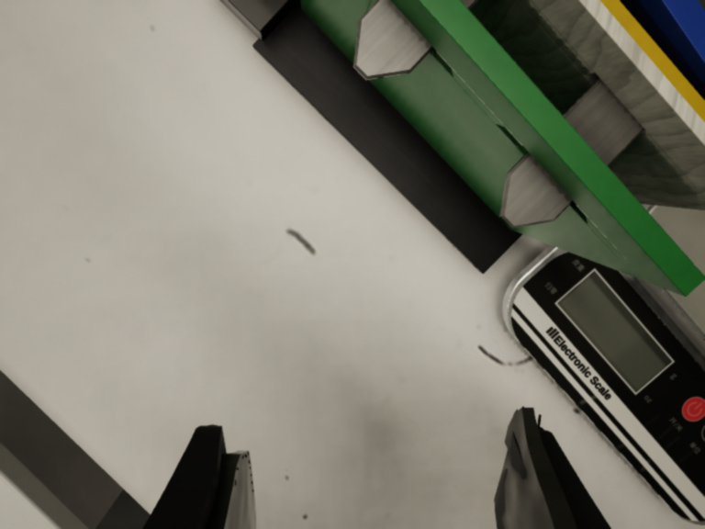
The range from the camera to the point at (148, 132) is 0.24 m.
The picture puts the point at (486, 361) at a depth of 0.26 m.
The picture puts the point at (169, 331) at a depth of 0.25 m.
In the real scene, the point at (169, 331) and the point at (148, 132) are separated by 0.08 m, point to point.
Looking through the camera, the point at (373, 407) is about 0.26 m away.
